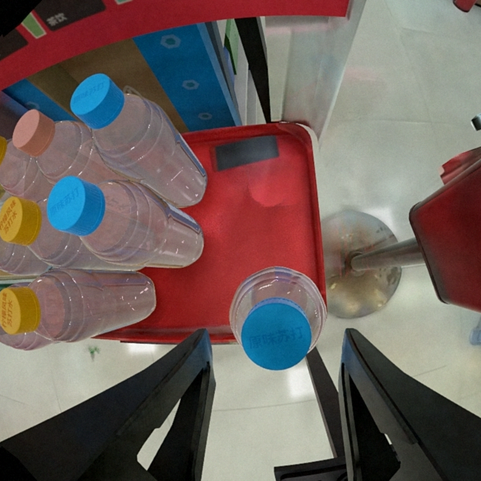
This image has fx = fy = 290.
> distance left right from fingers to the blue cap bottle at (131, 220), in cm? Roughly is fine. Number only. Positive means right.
-9
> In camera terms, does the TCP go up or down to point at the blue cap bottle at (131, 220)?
up
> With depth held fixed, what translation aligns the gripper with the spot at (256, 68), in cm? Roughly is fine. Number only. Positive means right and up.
(-3, 13)
